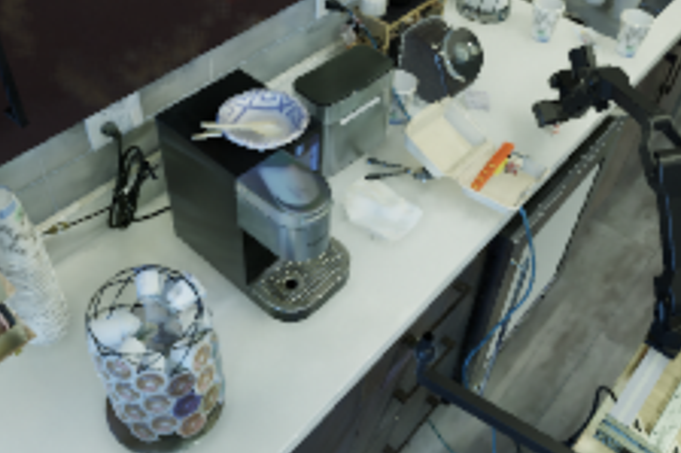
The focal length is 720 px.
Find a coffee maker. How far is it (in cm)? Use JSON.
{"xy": [259, 217], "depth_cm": 117.2}
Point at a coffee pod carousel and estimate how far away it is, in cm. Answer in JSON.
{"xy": [141, 381], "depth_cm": 102.7}
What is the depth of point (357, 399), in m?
1.423
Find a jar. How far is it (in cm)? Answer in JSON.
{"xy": [427, 59], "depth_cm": 176.3}
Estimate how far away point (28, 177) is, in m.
1.299
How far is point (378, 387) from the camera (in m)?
1.508
